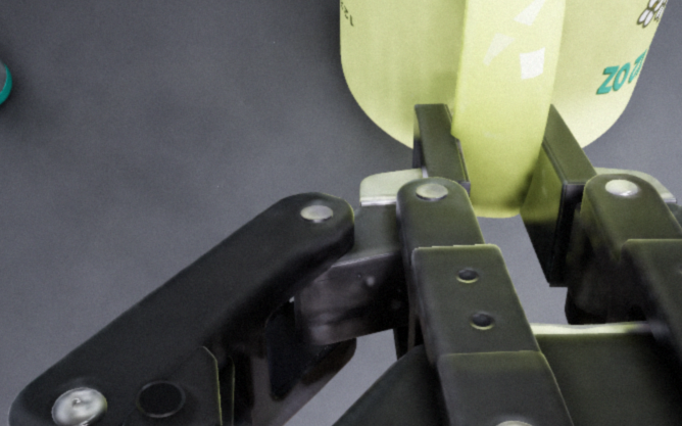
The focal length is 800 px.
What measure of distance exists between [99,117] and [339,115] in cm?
7.4

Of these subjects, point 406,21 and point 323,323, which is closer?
point 323,323

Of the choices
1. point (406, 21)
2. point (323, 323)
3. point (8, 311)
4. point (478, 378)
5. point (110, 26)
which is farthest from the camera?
point (110, 26)

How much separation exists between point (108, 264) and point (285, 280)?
13.8 centimetres

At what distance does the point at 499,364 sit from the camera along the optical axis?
8.4 centimetres

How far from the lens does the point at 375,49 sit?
0.651ft

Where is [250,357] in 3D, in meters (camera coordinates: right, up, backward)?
(-0.012, -0.019, -0.108)

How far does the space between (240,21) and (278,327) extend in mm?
147

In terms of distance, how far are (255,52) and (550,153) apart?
0.13 m

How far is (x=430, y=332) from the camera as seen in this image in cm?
9.1

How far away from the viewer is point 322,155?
0.24 m

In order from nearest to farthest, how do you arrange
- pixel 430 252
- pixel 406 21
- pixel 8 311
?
pixel 430 252
pixel 406 21
pixel 8 311

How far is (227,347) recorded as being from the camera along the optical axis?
0.10 meters

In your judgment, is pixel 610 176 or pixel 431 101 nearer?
pixel 610 176

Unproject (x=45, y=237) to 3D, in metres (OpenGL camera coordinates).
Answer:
(-0.087, -0.007, -0.235)

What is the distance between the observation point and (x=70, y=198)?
0.782 feet

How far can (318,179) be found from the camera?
0.24 meters

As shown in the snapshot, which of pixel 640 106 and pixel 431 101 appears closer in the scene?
pixel 431 101

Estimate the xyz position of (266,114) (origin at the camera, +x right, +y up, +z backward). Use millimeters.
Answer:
(-23, 30, -246)

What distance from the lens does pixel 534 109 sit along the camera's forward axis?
14.3cm

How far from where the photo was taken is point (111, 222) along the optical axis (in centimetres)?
23.7

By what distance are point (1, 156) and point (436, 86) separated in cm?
13.5
